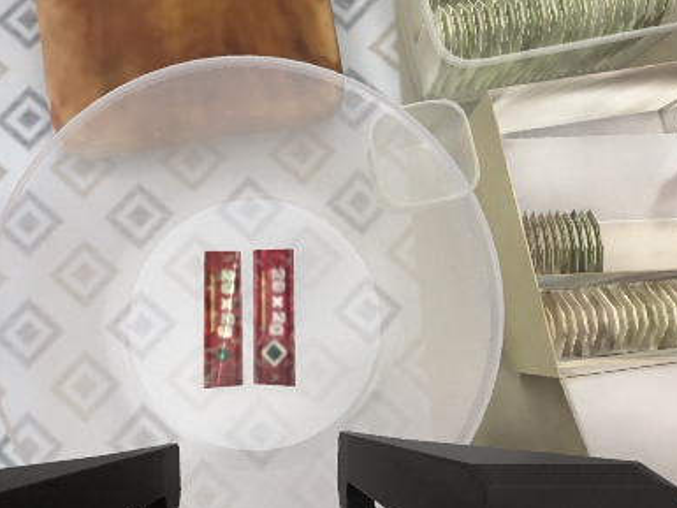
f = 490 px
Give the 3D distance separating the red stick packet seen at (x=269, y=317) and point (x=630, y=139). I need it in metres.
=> around 0.248 m
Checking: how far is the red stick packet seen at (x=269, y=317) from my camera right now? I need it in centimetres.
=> around 30.5 cm
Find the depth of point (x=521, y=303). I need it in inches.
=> around 11.5 in
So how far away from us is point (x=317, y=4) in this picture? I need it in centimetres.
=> around 33.9 cm
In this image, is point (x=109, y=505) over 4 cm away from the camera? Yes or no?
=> yes
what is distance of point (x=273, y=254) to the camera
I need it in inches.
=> around 12.4 in
